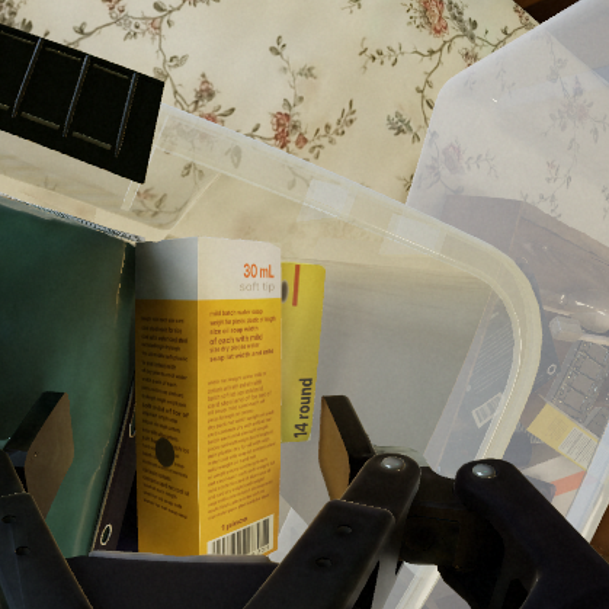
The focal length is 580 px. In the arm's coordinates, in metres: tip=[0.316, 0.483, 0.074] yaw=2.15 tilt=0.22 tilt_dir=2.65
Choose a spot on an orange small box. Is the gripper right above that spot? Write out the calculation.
Orange small box: at (185, 368)
Where the gripper would land: (172, 368)
Gap right in the picture ≈ 0.005 m
Gap up in the picture ≈ 0.002 m
Picture right, in the arm's axes = (cos(yaw), sin(yaw)) = (cos(2.15), sin(2.15)) = (-0.547, 0.837)
Picture up, in the arm's axes = (-sin(yaw), cos(yaw)) = (-0.837, -0.547)
Move = gap right × picture right + gap up × picture up = 0.005 × (-0.547, 0.837) + 0.002 × (-0.837, -0.547) = (-0.004, 0.003) m
Goal = tip + move = (0.316, 0.483) + (-0.004, 0.003) = (0.312, 0.486) m
Length of the move = √((-0.004)² + 0.003²) = 0.005 m
Lined up (within 0.02 m)? 0.005 < 0.02, so yes
